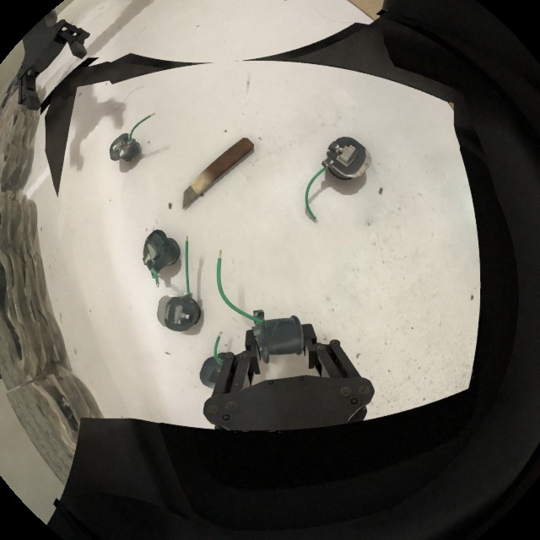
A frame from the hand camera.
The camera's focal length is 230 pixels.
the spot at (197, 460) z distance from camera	14mm
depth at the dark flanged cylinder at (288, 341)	155mm
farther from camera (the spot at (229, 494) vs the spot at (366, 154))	the spot at (366, 154)
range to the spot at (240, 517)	13mm
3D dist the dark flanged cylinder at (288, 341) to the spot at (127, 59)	161mm
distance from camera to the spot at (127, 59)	9mm
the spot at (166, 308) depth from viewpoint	203mm
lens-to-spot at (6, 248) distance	236mm
